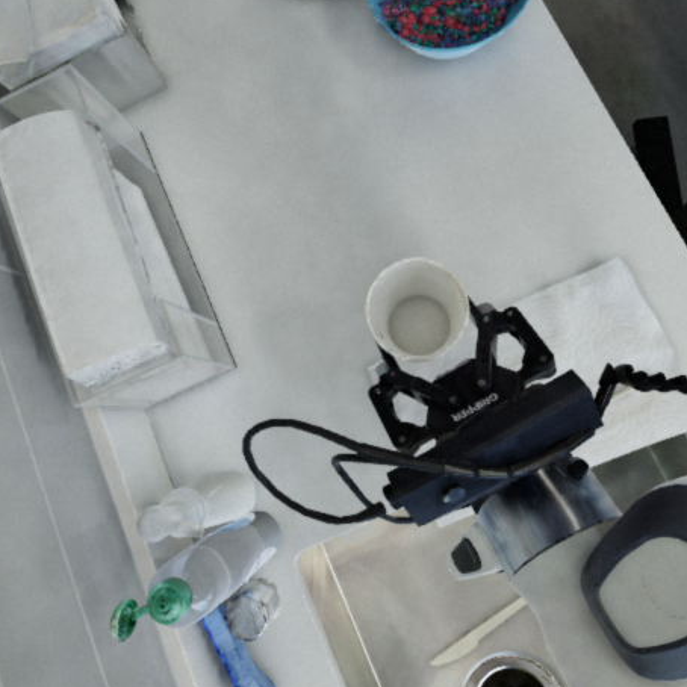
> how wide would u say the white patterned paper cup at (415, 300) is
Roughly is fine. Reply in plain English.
Somewhere near 3 in.
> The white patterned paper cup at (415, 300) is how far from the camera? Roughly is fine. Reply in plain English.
That's 25 in.
